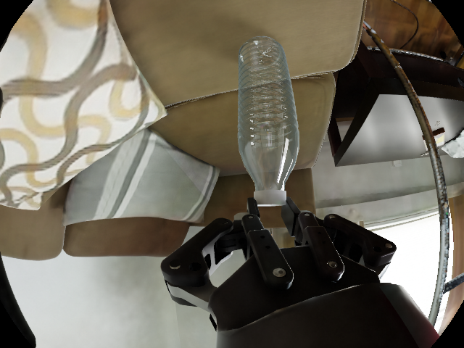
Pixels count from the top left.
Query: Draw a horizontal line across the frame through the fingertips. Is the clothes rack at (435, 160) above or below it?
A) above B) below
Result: A) above
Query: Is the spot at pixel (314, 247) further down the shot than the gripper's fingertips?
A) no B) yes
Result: B) yes
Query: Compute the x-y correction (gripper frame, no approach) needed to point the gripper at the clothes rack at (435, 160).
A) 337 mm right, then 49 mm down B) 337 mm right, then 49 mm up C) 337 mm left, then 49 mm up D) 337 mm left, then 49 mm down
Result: B) 337 mm right, then 49 mm up
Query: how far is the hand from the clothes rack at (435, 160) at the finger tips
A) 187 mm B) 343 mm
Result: B) 343 mm
